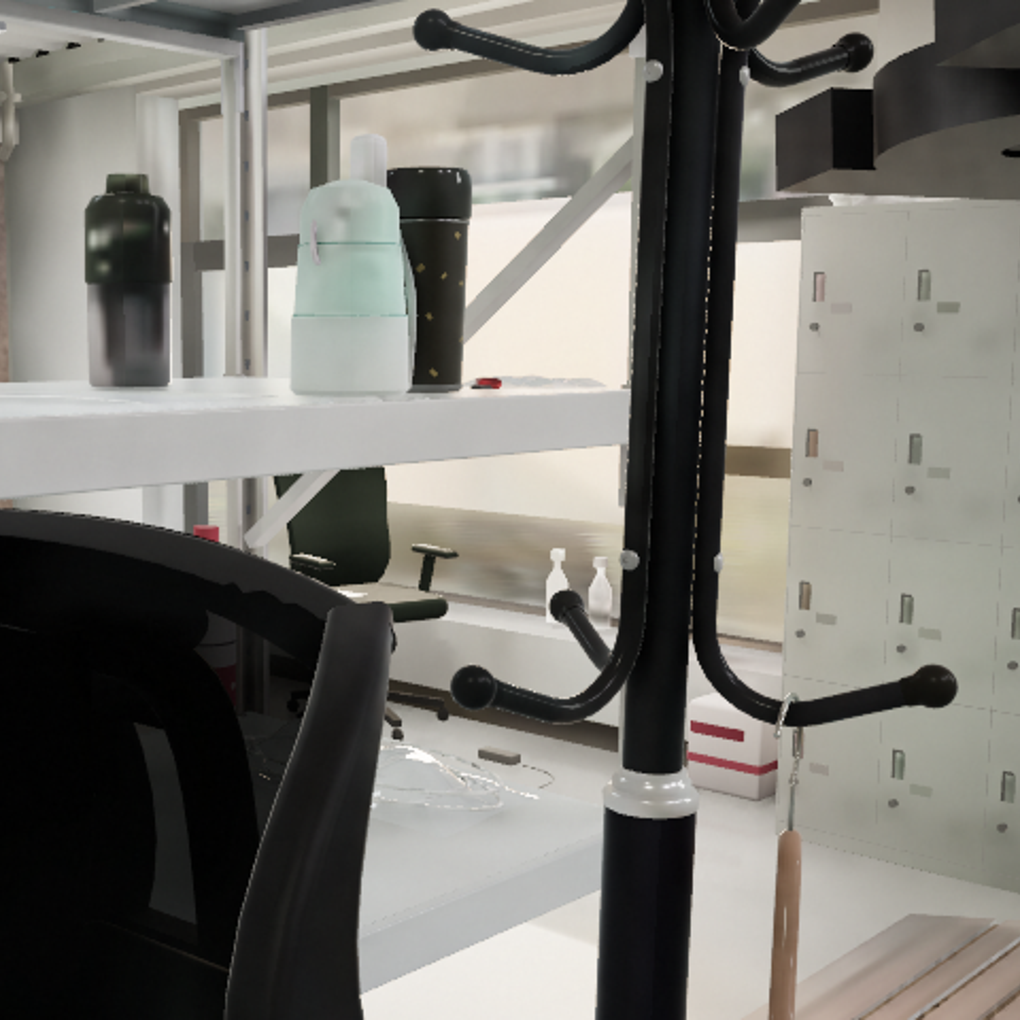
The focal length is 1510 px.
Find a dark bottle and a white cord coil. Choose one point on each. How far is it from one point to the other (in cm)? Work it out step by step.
Dark bottle: pixel (130, 358), depth ≈ 144.4 cm
White cord coil: pixel (411, 797), depth ≈ 149.7 cm
Offset in the image plane ≈ 51.0 cm
Depth offset = 149.7 - 144.4 = 5.3 cm
Distance = √(offset in the image plane² + depth offset²) = √(51.0² + 5.3²) = 51.3 cm
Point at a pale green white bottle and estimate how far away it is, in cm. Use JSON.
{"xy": [334, 279], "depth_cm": 122.8}
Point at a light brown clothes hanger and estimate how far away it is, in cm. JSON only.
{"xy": [791, 853], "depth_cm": 75.7}
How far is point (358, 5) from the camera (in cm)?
165.7
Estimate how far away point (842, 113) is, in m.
0.06
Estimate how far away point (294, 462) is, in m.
1.12
